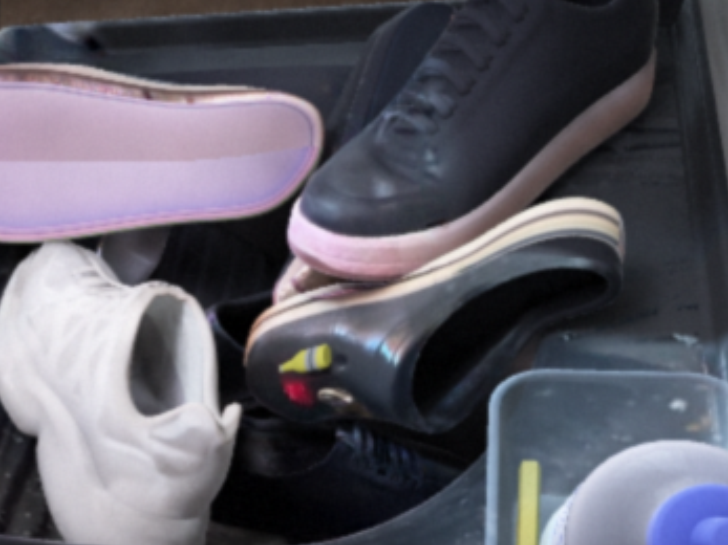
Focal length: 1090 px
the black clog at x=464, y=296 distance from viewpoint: 568 millimetres.
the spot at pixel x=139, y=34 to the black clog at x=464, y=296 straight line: 425 millimetres.
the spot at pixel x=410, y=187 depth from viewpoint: 613 millimetres.
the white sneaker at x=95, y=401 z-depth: 569 millimetres.
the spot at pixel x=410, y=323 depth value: 584 millimetres.
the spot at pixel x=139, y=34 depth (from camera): 863 millimetres.
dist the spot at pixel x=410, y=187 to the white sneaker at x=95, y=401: 208 millimetres.
